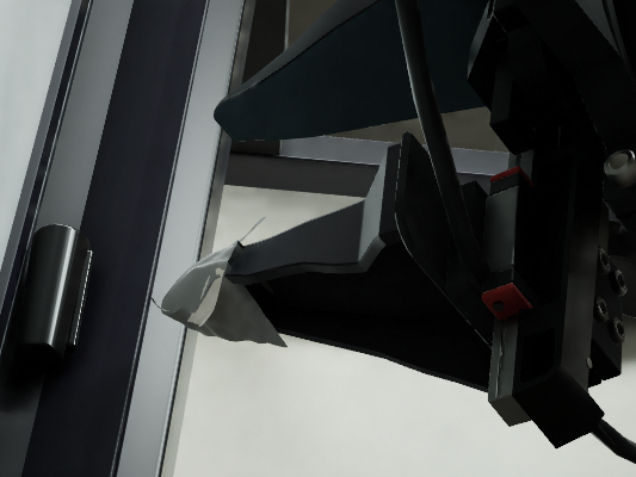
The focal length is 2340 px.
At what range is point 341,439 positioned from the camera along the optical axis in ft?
4.507

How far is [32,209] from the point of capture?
584 mm

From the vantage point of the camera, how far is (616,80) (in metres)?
0.449

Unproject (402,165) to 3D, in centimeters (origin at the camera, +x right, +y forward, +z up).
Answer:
(1.6, 44.5, 1.4)

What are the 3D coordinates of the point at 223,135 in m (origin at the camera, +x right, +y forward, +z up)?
(-0.044, 1.100, 0.049)

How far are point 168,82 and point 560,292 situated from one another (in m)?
0.204

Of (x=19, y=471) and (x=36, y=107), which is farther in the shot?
(x=36, y=107)

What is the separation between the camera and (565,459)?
1.367m

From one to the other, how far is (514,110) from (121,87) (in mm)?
188

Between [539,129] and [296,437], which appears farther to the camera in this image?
[296,437]

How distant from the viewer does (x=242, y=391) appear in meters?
1.397

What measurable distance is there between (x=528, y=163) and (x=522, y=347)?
0.049 m

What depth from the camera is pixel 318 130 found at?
544 mm

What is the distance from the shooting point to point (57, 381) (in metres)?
0.557

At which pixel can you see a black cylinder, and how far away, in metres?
[57, 259], 0.567 metres

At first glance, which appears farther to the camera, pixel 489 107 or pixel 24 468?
pixel 24 468

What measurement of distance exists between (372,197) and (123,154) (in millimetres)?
160

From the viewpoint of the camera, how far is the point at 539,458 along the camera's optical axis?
1.367 meters
